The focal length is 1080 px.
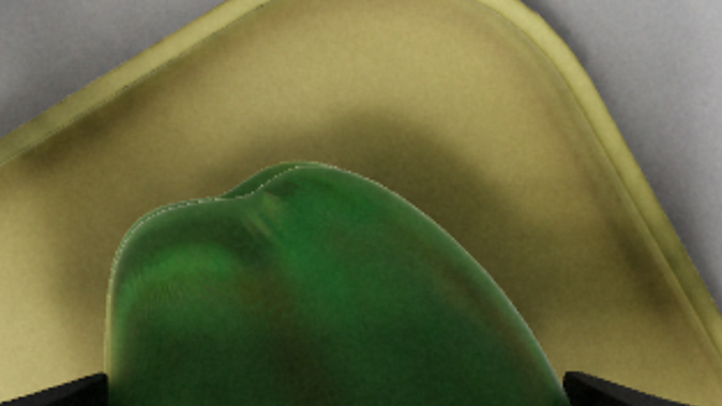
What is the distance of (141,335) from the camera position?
150 mm

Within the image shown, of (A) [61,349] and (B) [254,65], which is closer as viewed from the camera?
(B) [254,65]

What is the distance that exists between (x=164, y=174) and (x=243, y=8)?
0.044 meters

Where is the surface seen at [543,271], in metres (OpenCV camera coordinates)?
(0.036, 0.013, 0.216)

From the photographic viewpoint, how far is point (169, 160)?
0.209m

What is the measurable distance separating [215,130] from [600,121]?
0.072 metres

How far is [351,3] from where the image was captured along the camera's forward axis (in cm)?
19.9

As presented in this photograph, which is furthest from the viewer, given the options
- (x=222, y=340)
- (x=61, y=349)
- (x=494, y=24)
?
(x=61, y=349)

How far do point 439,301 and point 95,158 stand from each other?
3.47 inches

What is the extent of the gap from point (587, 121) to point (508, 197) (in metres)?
0.027

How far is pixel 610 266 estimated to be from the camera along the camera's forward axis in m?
0.216

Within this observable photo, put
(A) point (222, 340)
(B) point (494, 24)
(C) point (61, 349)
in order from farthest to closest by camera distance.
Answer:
(C) point (61, 349) → (B) point (494, 24) → (A) point (222, 340)

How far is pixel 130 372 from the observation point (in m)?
0.152

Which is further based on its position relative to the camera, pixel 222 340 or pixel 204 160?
pixel 204 160

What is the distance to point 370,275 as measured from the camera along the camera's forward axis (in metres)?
0.150

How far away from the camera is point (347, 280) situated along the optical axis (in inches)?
5.89

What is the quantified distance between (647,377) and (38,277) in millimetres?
125

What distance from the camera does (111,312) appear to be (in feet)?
0.514

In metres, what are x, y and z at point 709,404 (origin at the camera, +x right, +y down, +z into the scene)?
(0.071, 0.041, 0.226)

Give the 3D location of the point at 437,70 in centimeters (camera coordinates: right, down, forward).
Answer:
(1.4, -2.5, 20.3)

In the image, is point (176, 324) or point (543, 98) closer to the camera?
point (176, 324)

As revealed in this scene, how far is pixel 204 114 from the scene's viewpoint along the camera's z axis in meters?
0.206

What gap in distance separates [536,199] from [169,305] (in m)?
0.089
